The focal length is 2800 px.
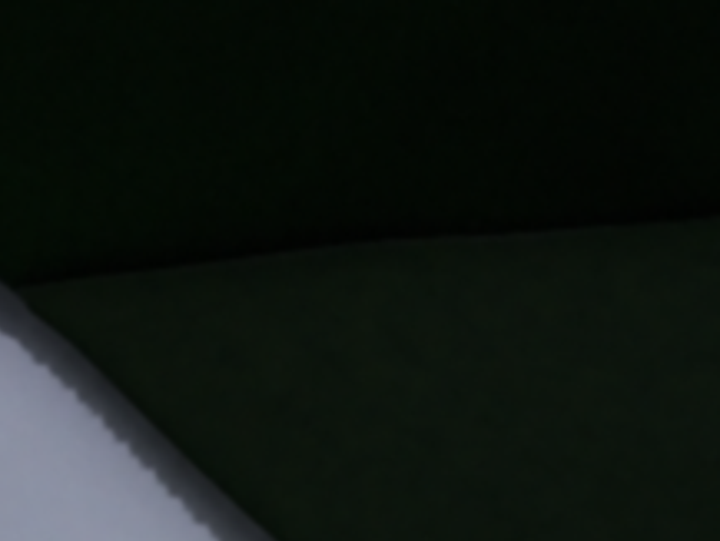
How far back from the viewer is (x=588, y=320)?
309 mm

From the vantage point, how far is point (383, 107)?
307mm

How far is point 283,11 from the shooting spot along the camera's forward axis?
30.1cm

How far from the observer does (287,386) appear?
0.31m

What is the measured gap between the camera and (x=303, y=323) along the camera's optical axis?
312mm

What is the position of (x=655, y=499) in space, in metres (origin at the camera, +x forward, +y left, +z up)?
(0.294, -0.031, -0.024)

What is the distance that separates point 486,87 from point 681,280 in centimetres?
3.2

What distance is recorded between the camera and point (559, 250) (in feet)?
1.04

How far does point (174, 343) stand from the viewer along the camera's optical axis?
1.033ft

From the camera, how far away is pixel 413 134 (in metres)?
0.31

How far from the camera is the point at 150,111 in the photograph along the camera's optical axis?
12.22 inches

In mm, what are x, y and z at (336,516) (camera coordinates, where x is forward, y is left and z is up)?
(298, 2, -26)

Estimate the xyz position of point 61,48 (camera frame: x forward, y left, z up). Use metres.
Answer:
(0.310, 0.033, 0.024)
